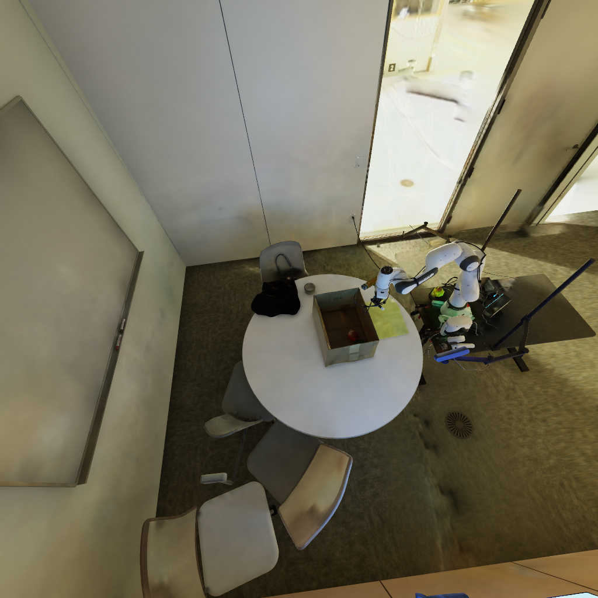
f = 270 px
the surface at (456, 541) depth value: 1.93 metres
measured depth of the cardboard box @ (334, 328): 2.17 metres
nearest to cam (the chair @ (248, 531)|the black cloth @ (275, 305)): The chair
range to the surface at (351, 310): 2.27 metres
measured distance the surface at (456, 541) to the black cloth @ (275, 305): 2.15 metres
